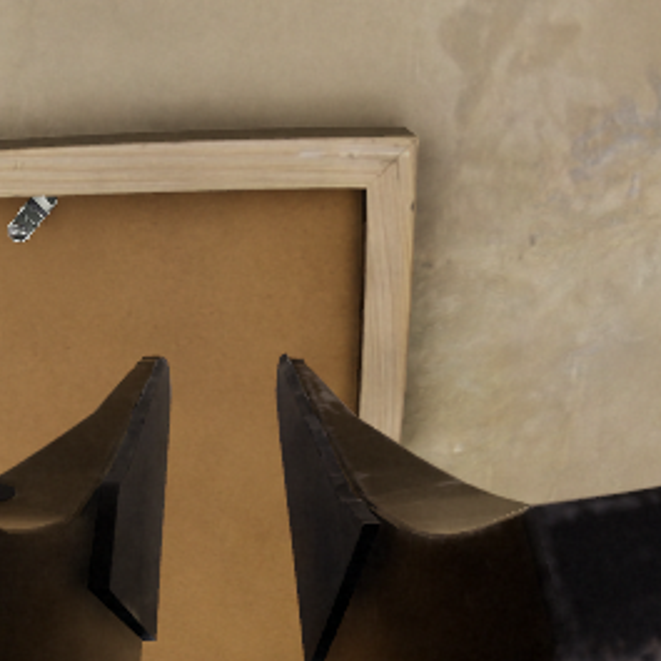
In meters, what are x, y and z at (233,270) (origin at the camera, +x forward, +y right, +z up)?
(0.219, -0.031, 0.019)

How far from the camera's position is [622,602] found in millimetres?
36

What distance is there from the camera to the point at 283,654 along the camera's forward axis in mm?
299

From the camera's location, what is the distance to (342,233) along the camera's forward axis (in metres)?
0.217

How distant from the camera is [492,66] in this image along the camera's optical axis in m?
0.211

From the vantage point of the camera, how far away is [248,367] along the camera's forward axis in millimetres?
234

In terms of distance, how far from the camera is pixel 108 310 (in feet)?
0.724

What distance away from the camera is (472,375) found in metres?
0.258

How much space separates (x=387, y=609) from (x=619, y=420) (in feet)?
0.766

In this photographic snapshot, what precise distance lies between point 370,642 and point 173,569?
0.211m

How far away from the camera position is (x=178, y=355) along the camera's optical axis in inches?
9.04

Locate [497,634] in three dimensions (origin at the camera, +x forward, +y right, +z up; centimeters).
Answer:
(4.3, 1.1, -2.0)

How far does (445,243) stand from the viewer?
0.235 m

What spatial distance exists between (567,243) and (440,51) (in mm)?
82

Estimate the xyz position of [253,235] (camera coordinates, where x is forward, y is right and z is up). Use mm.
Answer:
(214, -24, 29)
